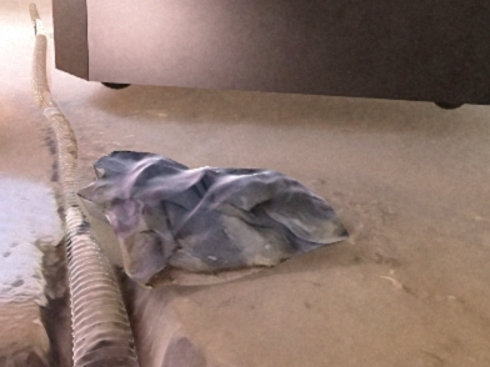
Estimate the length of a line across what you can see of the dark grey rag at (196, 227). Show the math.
True span ≈ 18.4 cm
Opposite edges: (87, 212), (334, 247)
Span in pixels = √((334 - 87)² + (247 - 212)²) = 249 px
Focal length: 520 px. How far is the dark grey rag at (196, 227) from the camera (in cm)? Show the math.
Distance from the camera = focal length × true span / span in pixels = 520 × 18.4 / 249 = 38.4 cm
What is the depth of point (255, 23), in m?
0.601
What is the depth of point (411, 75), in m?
0.612
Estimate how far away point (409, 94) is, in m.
0.620
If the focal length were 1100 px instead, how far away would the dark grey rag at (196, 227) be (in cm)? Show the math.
Distance from the camera = focal length × true span / span in pixels = 1100 × 18.4 / 249 = 81.3 cm
